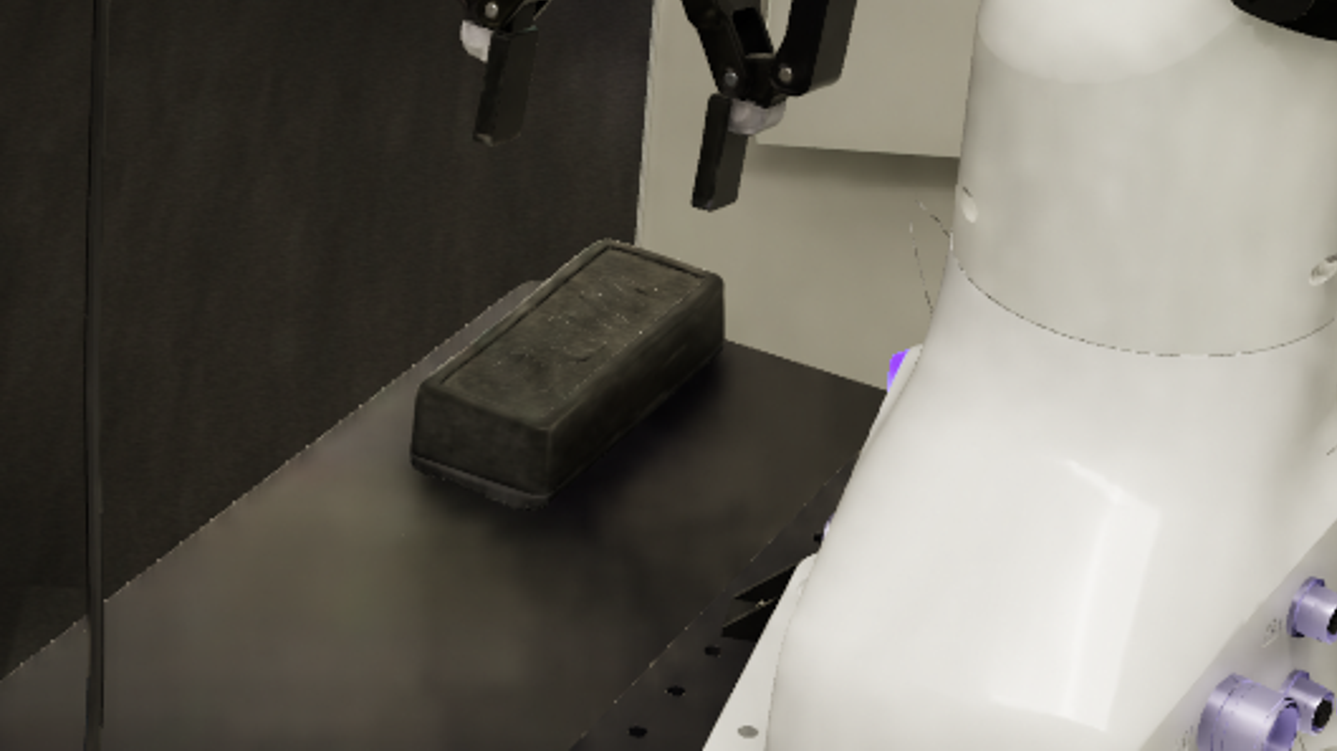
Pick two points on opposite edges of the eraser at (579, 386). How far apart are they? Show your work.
True size ~ 5.7 cm
Opposite edges: (513, 310), (624, 438)
Size in pixels = sqrt((624 - 513)**2 + (438 - 310)**2) = 169 px
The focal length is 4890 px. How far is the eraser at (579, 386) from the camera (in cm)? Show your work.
Depth = focal length * true size / size in pixels = 4890 * 5.7 / 169 = 164.9 cm
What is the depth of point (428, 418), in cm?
155.3
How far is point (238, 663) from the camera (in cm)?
145.7
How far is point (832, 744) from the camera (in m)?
1.284
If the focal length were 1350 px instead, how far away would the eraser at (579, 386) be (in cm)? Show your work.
Depth = focal length * true size / size in pixels = 1350 * 5.7 / 169 = 45.5 cm
